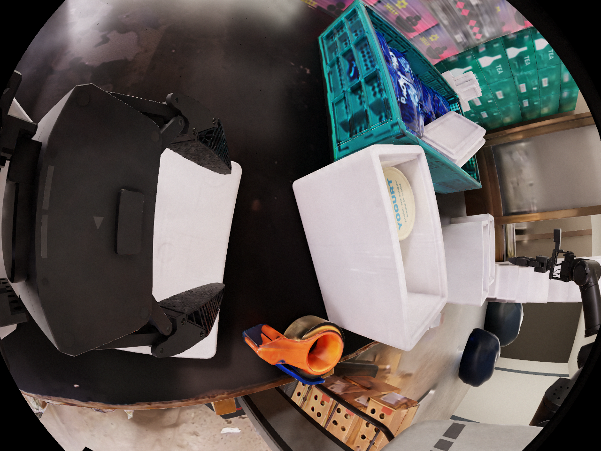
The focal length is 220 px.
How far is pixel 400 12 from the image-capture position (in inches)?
20.13

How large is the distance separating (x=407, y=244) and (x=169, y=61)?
53.5cm

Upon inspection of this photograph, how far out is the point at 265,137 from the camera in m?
0.362

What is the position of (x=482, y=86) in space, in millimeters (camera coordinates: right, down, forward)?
(1187, -906, 913)

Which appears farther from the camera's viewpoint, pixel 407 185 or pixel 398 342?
pixel 407 185

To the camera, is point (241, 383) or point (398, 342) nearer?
point (398, 342)

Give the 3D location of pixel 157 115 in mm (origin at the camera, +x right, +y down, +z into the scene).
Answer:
(-71, -55, 87)

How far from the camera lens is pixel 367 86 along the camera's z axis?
35.1 cm

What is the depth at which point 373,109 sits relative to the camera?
0.344 metres

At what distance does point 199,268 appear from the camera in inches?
10.45

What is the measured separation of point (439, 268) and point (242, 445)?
1689mm

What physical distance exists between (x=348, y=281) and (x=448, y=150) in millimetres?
492

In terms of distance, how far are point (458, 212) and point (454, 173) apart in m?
0.544

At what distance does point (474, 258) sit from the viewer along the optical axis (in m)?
0.564

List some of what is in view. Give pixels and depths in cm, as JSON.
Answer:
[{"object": "black trolley", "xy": [336, 399], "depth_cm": 77.3}, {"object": "white foam box", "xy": [347, 209], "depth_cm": 28.8}]

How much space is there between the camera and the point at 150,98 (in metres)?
0.255

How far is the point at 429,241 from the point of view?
33.5 centimetres

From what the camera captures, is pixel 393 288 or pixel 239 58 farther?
pixel 239 58
